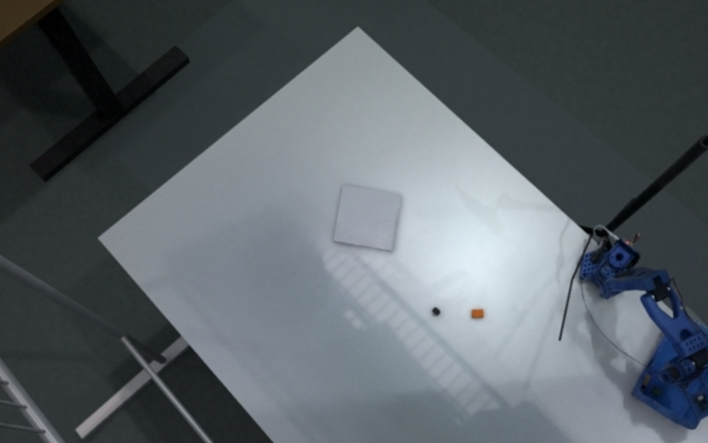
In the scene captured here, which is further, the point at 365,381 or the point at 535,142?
the point at 535,142

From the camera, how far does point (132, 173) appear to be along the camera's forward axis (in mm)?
2534

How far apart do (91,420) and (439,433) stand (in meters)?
1.21

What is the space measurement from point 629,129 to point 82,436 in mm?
2020

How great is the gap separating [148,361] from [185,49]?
3.656 feet

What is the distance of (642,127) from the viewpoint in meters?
2.55

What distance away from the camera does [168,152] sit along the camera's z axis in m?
2.56

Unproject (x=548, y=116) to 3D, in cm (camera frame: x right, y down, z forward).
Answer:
(67.2, -36.1, 257.5)

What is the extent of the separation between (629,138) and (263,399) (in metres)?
1.63

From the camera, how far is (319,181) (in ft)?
5.62

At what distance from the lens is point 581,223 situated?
8.023ft

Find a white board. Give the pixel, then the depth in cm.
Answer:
[362, 221], 167.2 cm

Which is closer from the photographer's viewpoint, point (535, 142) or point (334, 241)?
point (334, 241)

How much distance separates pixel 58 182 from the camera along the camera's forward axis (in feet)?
8.30

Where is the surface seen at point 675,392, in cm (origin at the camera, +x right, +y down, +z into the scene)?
(66.1, 35.2, 154.0)

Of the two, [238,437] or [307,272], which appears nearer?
[307,272]

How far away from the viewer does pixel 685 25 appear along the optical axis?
2685 millimetres

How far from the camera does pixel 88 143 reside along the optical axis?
2.55 metres
